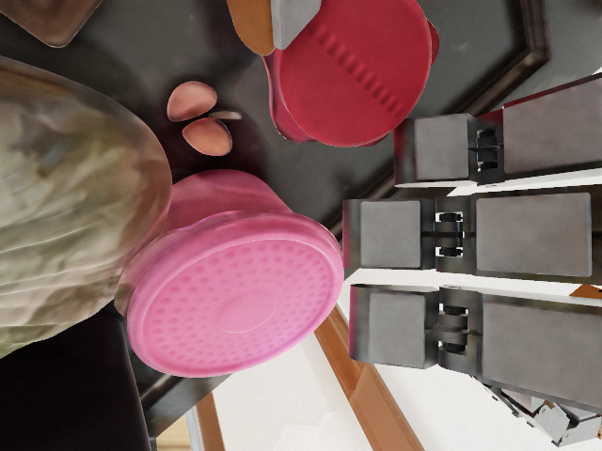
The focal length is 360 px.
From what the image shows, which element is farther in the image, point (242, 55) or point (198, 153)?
point (198, 153)

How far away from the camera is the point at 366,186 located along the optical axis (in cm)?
32.3

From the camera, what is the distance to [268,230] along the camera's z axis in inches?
7.12

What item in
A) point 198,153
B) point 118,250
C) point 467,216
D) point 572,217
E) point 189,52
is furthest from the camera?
point 198,153

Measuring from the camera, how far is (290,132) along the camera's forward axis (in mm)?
163

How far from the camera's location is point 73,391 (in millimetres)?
223

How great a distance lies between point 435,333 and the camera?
13.9cm

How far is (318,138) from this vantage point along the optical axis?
151 millimetres

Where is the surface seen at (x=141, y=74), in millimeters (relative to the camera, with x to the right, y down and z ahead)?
(-89, -84, 197)

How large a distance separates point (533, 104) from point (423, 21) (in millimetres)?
51

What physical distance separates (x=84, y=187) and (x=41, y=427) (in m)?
0.146

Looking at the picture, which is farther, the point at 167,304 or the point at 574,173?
the point at 167,304

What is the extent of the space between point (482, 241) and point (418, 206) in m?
0.026

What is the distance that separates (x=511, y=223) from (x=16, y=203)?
0.174 meters

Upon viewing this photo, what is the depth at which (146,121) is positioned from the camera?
0.213m

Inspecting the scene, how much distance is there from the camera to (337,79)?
0.446 feet

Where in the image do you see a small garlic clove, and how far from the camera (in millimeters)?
[196,96], 204 millimeters

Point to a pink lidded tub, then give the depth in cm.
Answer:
(197, 204), 20.9 cm

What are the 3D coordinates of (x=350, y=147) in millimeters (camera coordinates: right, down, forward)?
(40, -63, 288)
